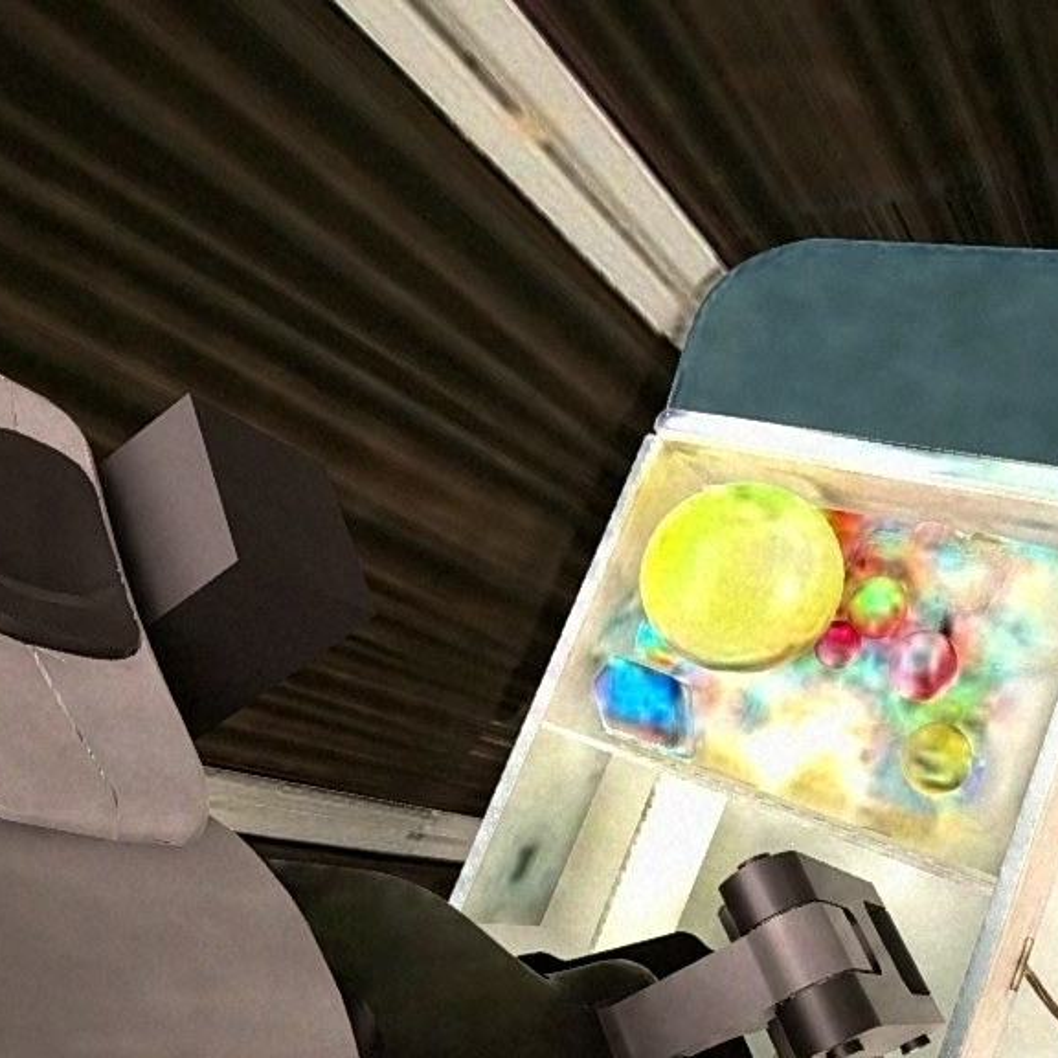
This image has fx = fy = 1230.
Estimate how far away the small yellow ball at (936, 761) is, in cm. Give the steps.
Actual span: about 1.7 cm
Opposite edges: (936, 722), (936, 795)
Span in pixels = 795 - 722 = 73 px
Distance from the camera = focal length * actual span / span in pixels = 1230 * 1.7 / 73 = 28.6 cm
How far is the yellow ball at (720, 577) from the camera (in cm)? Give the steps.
Actual span: about 4.7 cm
Opposite edges: (641, 577), (842, 577)
Span in pixels = 842 - 641 = 201 px
Distance from the camera = focal length * actual span / span in pixels = 1230 * 4.7 / 201 = 28.8 cm
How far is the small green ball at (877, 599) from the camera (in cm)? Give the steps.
Actual span: about 1.5 cm
Opposite edges: (877, 576), (877, 638)
Span in pixels = 638 - 576 = 62 px
Distance from the camera = focal length * actual span / span in pixels = 1230 * 1.5 / 62 = 29.8 cm
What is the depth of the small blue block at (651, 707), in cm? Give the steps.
Actual span: about 2.8 cm
Opposite edges: (593, 686), (694, 723)
Span in pixels = sqrt((694 - 593)^2 + (723 - 686)^2) = 108 px
Distance from the camera = focal length * actual span / span in pixels = 1230 * 2.8 / 108 = 31.9 cm
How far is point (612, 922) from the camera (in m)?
0.29
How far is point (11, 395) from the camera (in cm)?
14.1
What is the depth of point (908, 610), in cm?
29.8
